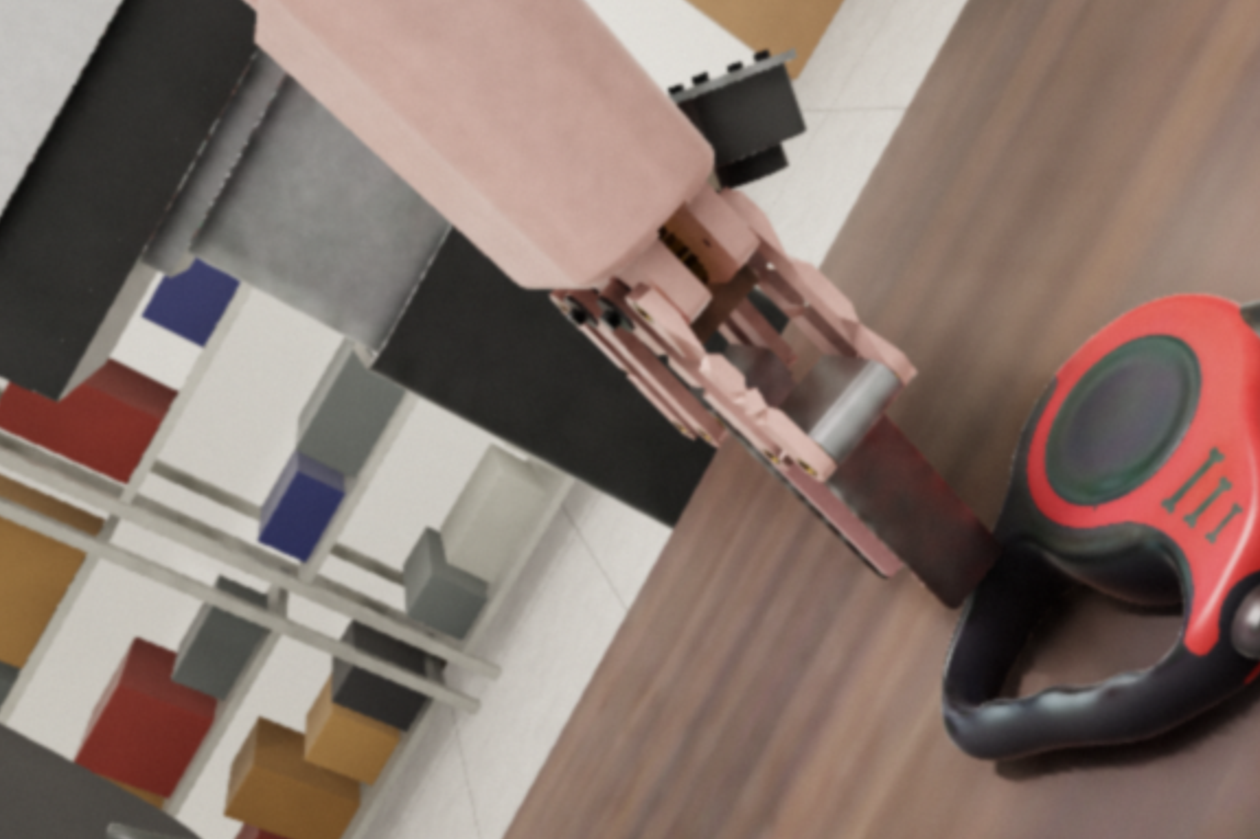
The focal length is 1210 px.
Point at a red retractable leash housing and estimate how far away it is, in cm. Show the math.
Location: (1221, 507)
Opposite edges: (1099, 744), (1250, 302)
Apparent size = √((1250 − 1099)² + (744 − 302)²) = 467 px
Actual size ≈ 10.9 cm
Depth = focal length × actual size / apparent size = 1210 × 10.9 / 467 = 28.2 cm
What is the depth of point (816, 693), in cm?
41.0
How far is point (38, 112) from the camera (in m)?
0.51
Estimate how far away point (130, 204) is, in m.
0.53
